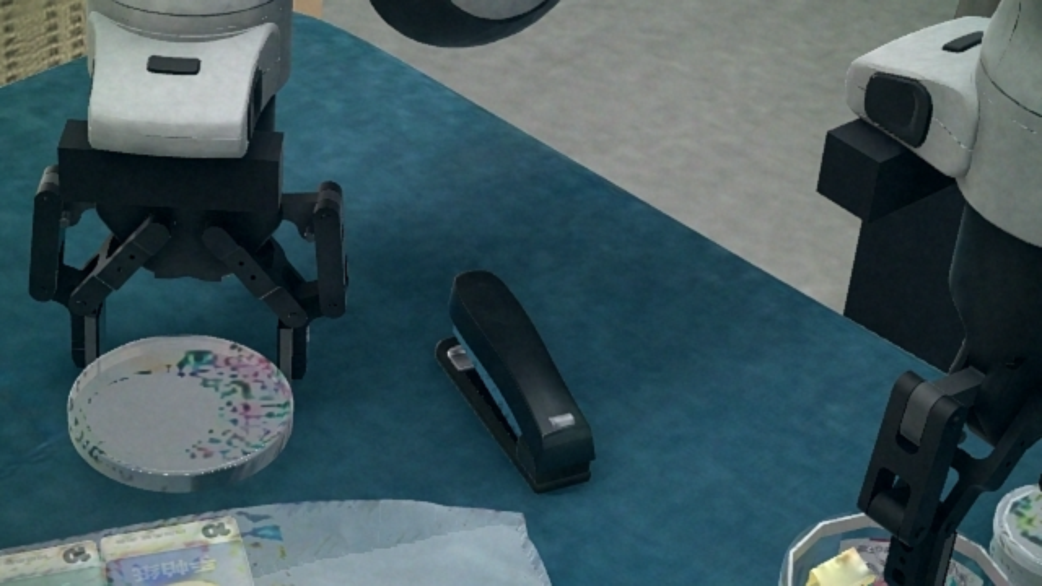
### What's the real length of the black stapler, longest dimension? In millimetres, please.
roughly 115mm

